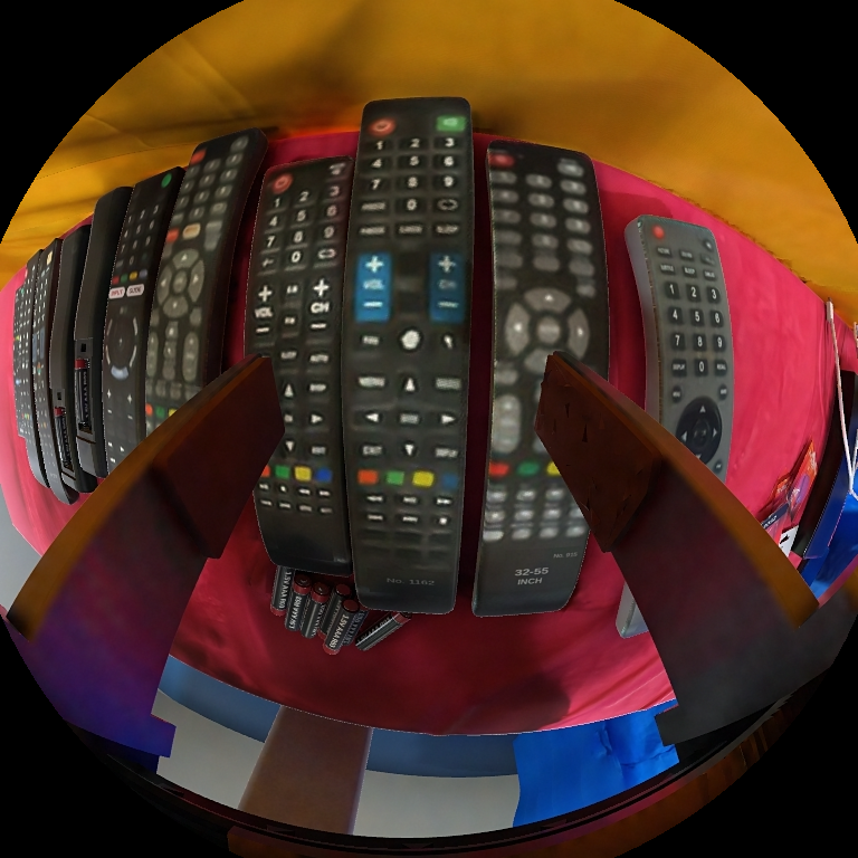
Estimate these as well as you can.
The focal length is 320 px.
Query: 3 inches of clearance, enough for the black remote seen at <412, 353>?
Result: yes
Query: How much distance separates the camera from the black remote seen at <412, 353>? I need it in inches. Digits only.
Result: 4.1
Query: If you stretched a string from the black remote seen at <412, 353> straight to the grey remote seen at <676, 260>, how long would it be? I need it in inches. Digits only.
Result: 4.5
Query: Camera-to-grey remote seen at <676, 260> range? I need it in inches. Digits only.
Result: 3.5
